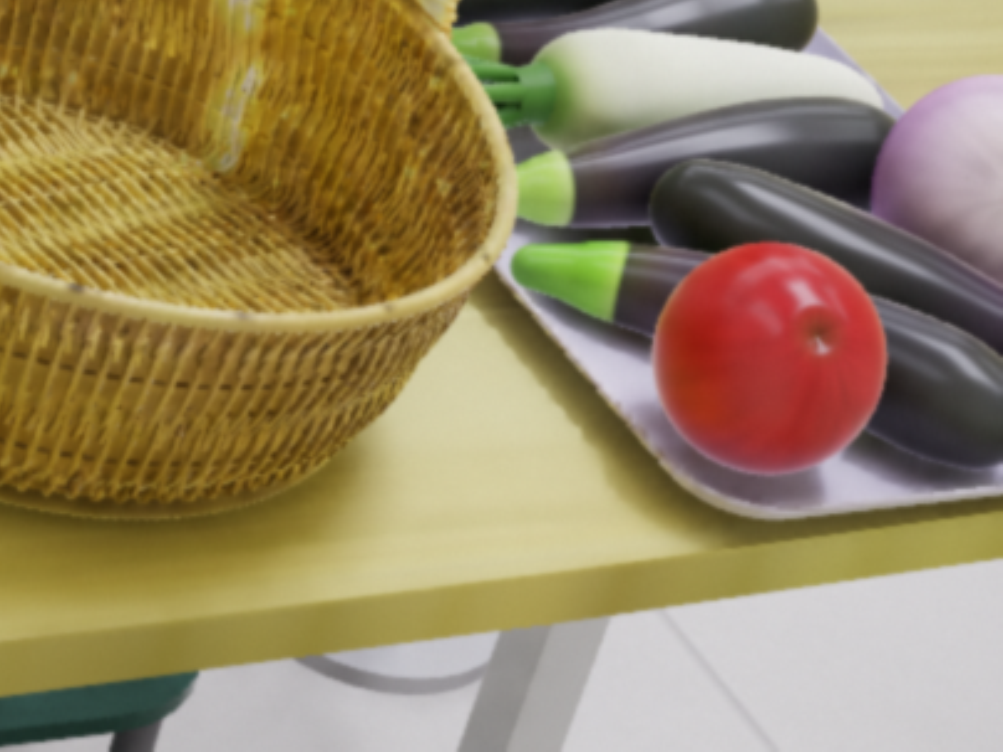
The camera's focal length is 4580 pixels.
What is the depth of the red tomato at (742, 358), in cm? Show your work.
Real size ≈ 6.9 cm
Endpoints: (653, 358), (886, 358)
Apparent size = 886 - 653 = 233 px
Distance from the camera = focal length * real size / apparent size = 4580 * 6.9 / 233 = 135.6 cm
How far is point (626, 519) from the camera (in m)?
1.36
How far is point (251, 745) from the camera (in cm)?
245.3
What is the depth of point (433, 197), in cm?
137.0
